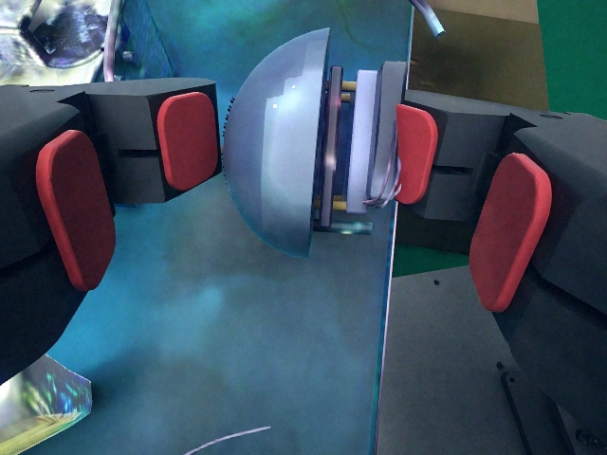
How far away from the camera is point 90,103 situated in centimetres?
10.8

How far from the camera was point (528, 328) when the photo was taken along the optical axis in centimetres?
6.8

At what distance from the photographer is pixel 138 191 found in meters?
0.12

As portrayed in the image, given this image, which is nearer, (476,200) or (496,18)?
(476,200)

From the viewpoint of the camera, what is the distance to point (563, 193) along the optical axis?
0.197 ft

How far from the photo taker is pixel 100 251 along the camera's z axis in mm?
85

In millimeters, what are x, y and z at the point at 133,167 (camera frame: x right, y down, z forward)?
(-59, -21, 119)

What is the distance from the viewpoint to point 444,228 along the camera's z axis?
891 millimetres

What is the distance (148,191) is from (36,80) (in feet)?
0.41

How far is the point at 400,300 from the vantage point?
0.56 metres

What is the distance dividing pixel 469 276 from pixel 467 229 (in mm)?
327

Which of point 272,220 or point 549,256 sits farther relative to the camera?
point 272,220

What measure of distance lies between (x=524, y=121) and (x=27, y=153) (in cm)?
11.6

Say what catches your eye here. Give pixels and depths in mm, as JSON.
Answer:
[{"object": "grey cover", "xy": [284, 154], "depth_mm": 116}]

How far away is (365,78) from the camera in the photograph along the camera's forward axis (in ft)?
0.45

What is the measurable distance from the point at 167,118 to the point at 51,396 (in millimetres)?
123

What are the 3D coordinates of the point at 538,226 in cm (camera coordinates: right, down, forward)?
(4.4, 0.0, 6.4)

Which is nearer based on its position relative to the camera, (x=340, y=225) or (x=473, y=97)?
(x=340, y=225)
